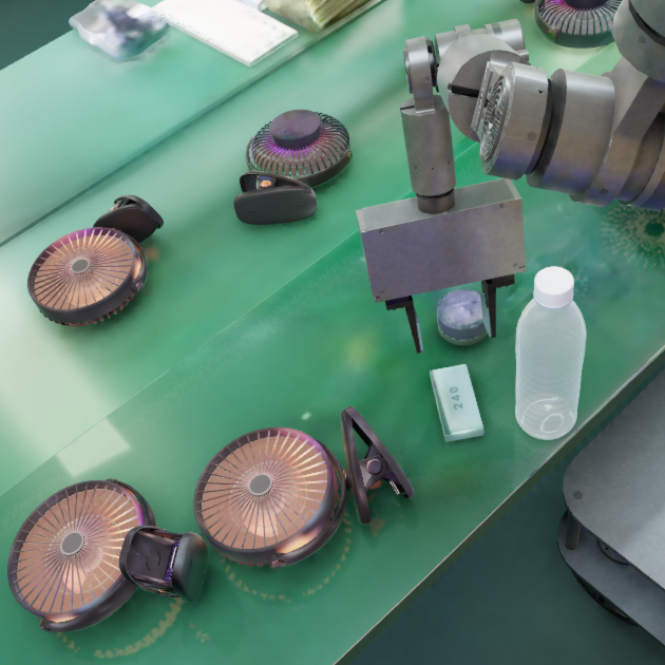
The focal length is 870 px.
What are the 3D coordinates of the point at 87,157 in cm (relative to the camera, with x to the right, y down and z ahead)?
(-38.8, -27.6, 136.8)

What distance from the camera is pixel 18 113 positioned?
1.474 m

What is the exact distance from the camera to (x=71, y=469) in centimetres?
100.4

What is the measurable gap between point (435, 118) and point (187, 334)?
497 mm

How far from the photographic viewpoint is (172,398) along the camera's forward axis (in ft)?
3.430

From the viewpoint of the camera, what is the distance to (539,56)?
136.2 cm

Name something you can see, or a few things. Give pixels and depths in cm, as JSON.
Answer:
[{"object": "fan", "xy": [88, 278], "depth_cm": 112.3}, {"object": "light blue block", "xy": [461, 416], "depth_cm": 94.9}, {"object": "clear water bottle", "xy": [538, 376], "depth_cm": 83.9}]

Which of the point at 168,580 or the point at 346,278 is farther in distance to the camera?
the point at 346,278

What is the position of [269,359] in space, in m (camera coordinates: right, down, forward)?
(-0.077, 0.033, 1.060)

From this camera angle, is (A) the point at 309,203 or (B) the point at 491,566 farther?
(B) the point at 491,566

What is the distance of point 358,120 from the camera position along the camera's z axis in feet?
4.368

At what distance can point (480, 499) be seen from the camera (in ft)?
2.958

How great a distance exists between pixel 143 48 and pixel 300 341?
2.397 ft

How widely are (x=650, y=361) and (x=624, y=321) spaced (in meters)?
0.063

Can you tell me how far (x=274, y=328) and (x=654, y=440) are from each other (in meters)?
0.588

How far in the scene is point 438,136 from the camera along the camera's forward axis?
0.756 m

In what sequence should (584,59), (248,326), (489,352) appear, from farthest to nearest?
(584,59)
(248,326)
(489,352)

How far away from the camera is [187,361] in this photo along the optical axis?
107.8cm
